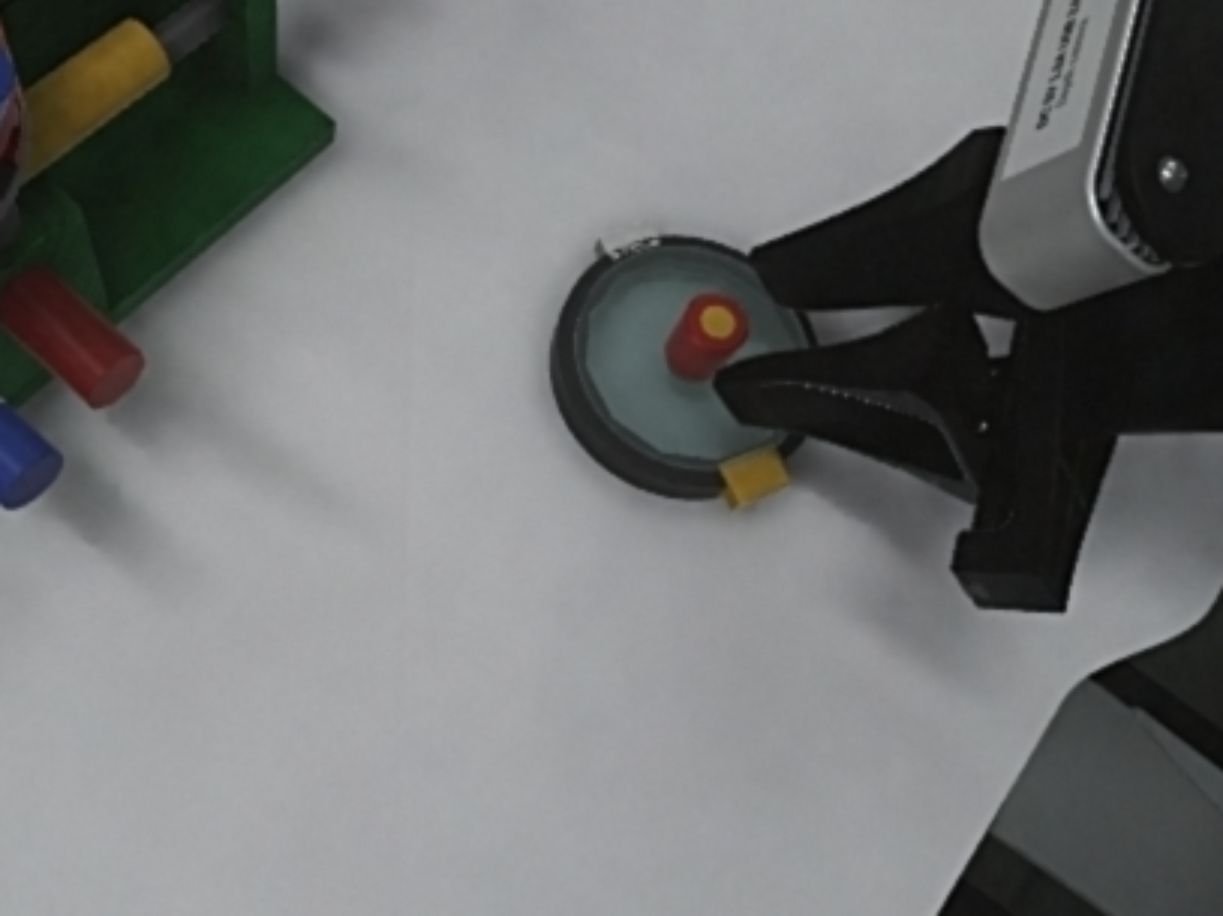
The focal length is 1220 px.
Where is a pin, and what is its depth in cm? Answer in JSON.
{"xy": [118, 64], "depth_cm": 27.9}
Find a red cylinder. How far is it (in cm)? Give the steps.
Position in the image: (94, 355)
Opposite edges: (9, 283), (128, 390)
Size in pixels = sqrt((128 - 9)**2 + (390 - 283)**2) = 160 px
Physical size ~ 3.6 cm
Distance from the camera = focal length * physical size / size in pixels = 1220 * 3.6 / 160 = 27.4 cm
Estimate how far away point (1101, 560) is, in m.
0.376
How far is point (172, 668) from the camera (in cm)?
32.0
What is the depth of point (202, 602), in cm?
32.6
